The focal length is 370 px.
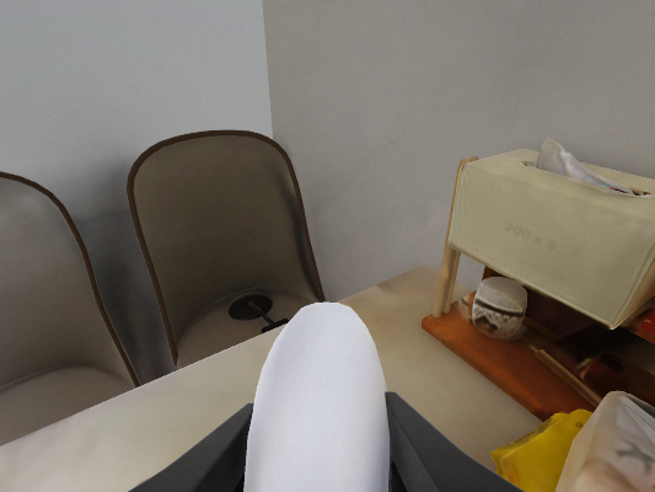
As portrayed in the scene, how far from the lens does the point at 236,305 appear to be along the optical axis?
1062 mm

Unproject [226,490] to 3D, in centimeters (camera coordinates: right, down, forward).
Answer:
(-1.7, 4.2, 6.4)

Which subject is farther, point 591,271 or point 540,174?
point 540,174

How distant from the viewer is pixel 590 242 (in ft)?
1.04

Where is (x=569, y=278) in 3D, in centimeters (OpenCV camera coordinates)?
(22.5, 3.0, 34.1)

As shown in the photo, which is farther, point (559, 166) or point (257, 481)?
point (559, 166)

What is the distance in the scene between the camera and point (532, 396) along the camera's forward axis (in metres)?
0.42

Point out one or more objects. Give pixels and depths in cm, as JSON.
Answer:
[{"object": "white patterned jar", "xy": [495, 301], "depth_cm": 47.2}, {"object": "cream tissue box", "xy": [578, 238], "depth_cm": 32.6}]

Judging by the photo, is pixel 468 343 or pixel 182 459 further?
pixel 468 343

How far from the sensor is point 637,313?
1.130 feet

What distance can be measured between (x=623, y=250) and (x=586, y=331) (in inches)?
8.63

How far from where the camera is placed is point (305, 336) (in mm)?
97

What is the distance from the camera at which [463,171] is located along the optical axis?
0.41 m

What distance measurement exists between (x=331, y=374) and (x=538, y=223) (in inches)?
13.44

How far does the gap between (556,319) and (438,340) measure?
0.527 ft

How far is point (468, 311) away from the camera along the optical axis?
0.55m

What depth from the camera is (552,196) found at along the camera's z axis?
336 millimetres

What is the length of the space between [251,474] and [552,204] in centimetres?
35.8
